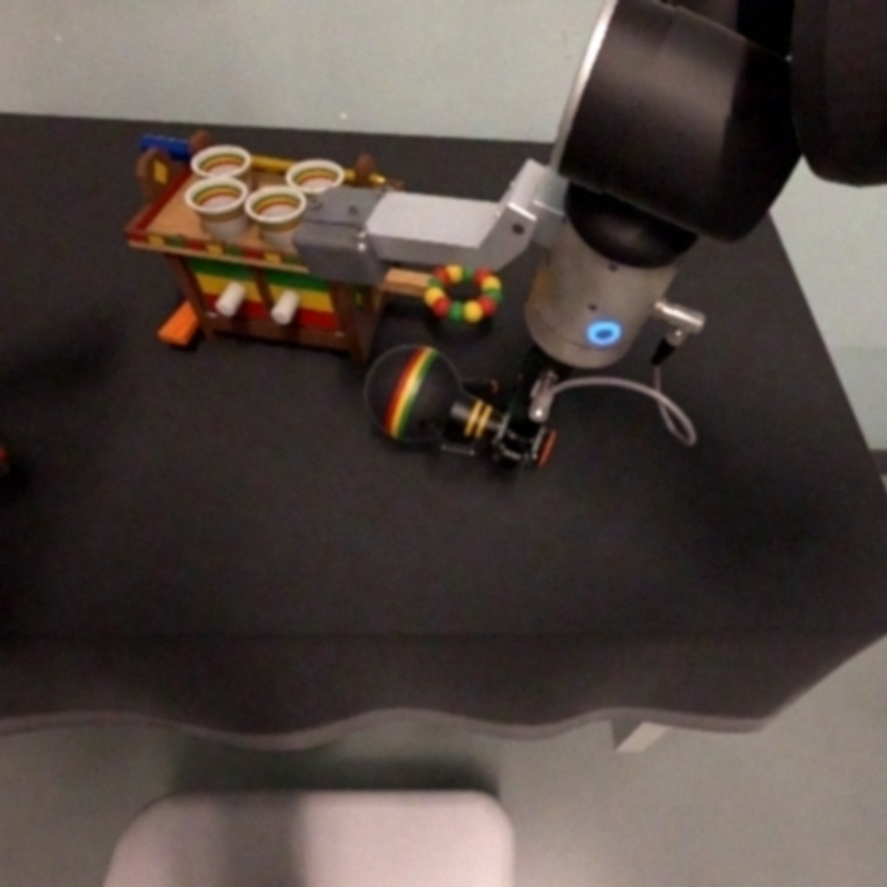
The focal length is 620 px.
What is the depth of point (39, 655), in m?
0.41
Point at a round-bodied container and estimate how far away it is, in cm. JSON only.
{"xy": [435, 403], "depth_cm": 41.0}
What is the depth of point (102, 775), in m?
0.98
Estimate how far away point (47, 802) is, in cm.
95.3
